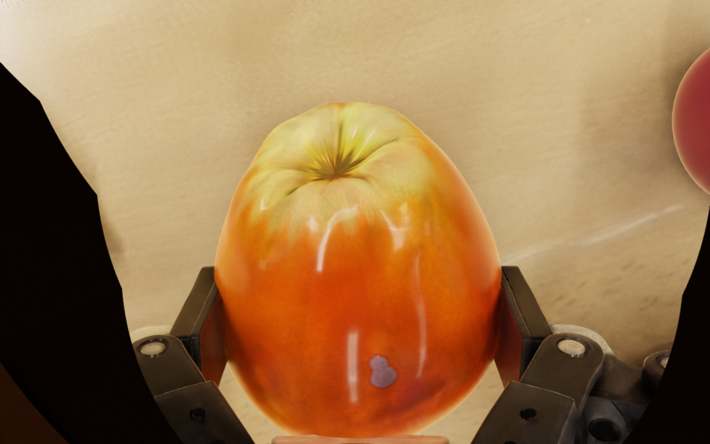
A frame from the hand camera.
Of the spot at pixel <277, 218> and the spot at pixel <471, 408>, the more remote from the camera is the spot at pixel <471, 408>.
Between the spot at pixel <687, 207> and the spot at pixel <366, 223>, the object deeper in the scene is the spot at pixel <687, 207>.
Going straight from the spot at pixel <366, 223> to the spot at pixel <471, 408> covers 14.4 cm.
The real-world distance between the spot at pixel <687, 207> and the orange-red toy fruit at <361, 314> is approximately 14.0 cm.
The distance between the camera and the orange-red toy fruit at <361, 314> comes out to 13.8 cm.
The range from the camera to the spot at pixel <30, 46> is 20.8 cm.
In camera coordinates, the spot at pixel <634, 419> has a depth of 12.6 cm.
